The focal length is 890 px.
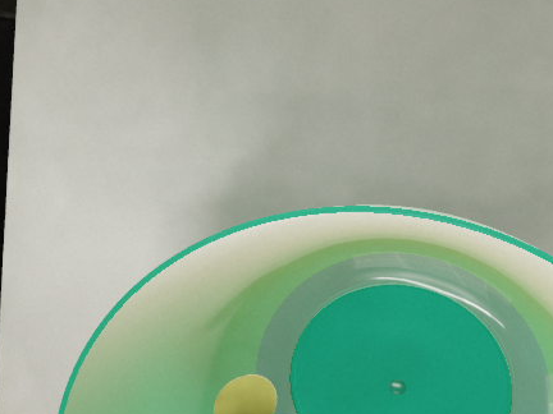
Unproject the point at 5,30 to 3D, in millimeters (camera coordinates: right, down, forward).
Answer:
(-241, -157, 777)

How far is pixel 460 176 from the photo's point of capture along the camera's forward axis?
261mm

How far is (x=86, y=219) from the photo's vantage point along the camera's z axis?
29.0 centimetres

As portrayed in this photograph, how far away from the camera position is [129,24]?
272 millimetres

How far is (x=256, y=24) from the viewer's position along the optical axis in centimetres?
26.4

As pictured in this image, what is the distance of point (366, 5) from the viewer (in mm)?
256

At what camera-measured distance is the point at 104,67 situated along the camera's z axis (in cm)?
27.7

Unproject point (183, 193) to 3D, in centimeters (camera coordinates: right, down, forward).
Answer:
(-3.0, -0.4, 28.0)

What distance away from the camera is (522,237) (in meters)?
0.26

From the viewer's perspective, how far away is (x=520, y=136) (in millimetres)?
255

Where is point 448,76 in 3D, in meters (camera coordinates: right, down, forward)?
(0.048, -0.037, 0.255)

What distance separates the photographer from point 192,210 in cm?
28.1
